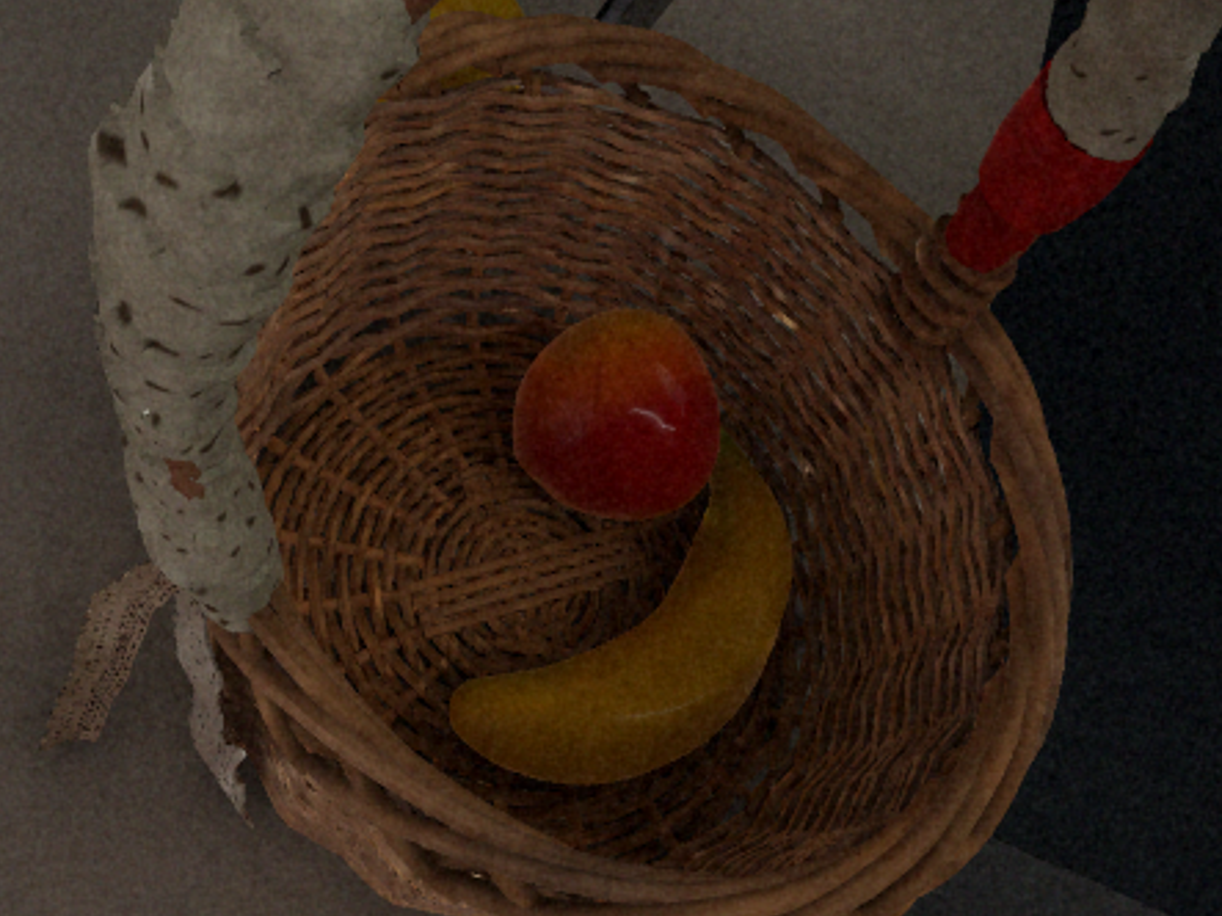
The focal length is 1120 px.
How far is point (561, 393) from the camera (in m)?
0.280
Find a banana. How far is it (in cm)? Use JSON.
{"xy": [624, 699], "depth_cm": 27.4}
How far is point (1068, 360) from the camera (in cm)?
154.2
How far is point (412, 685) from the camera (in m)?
0.295
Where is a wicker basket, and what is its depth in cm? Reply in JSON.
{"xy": [227, 117], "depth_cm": 9.6}
